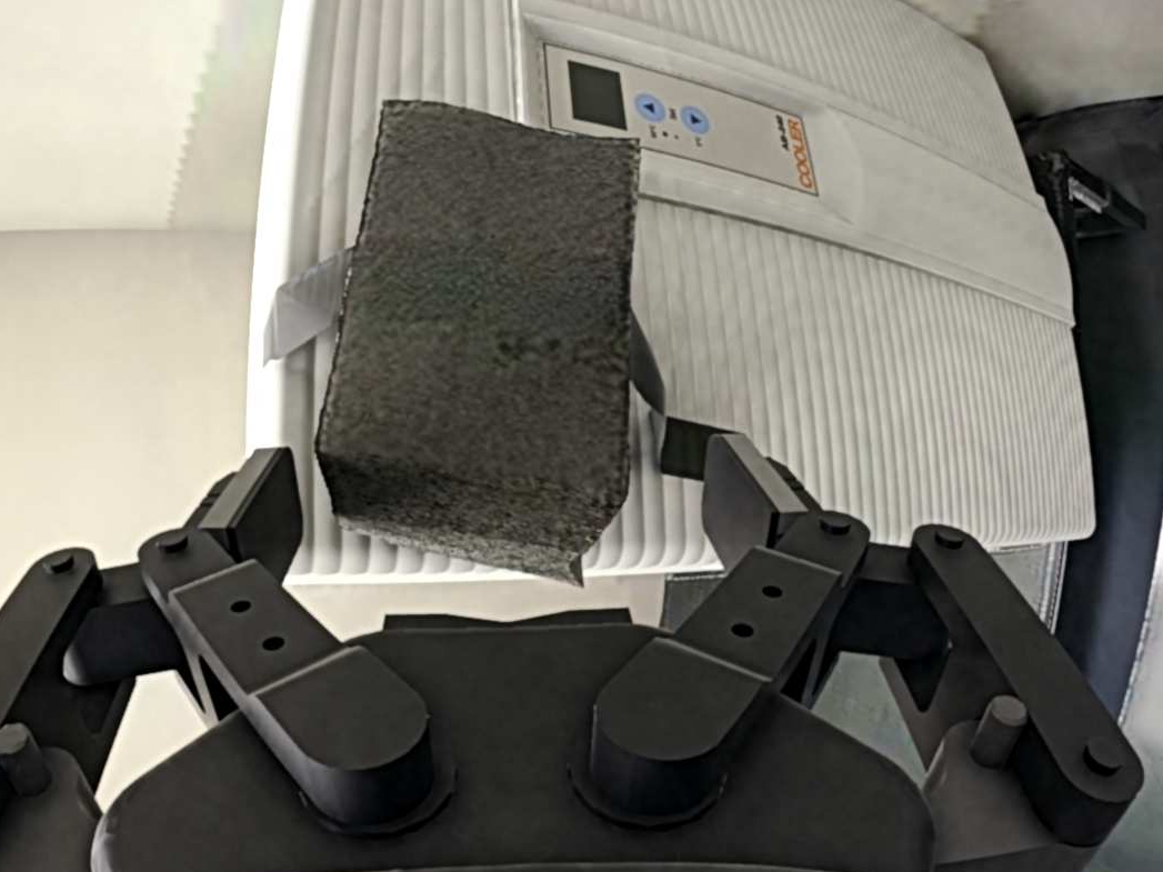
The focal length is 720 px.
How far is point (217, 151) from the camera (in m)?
0.703
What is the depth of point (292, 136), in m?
0.204
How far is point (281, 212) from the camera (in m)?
0.202
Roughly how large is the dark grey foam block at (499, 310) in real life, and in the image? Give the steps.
True span ≈ 10.2 cm
Edge pixels: (454, 558), (533, 127)
Span in pixels = √((533 − 454)² + (558 − 127)²) = 438 px
